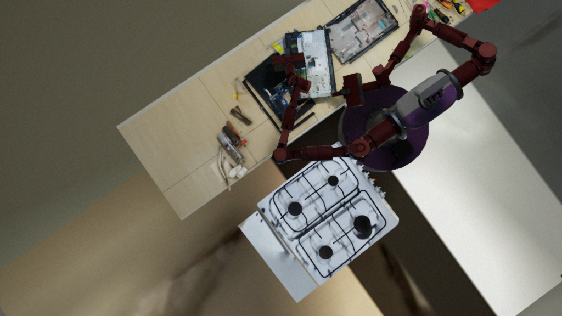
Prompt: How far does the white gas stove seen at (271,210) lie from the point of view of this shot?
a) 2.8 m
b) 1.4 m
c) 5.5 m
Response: a)

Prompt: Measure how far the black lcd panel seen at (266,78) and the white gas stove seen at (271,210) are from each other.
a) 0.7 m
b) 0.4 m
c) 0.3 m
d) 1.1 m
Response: a)

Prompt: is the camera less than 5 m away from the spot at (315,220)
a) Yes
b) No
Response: a)

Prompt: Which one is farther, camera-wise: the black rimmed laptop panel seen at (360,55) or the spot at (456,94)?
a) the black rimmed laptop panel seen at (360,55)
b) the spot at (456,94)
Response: a)

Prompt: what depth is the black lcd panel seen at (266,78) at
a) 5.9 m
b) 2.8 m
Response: b)

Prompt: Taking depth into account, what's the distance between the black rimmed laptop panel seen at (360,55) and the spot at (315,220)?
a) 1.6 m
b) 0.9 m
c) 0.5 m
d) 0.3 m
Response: b)

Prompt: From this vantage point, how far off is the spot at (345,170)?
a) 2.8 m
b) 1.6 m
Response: a)

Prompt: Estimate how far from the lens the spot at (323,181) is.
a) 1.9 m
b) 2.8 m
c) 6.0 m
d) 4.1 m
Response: b)

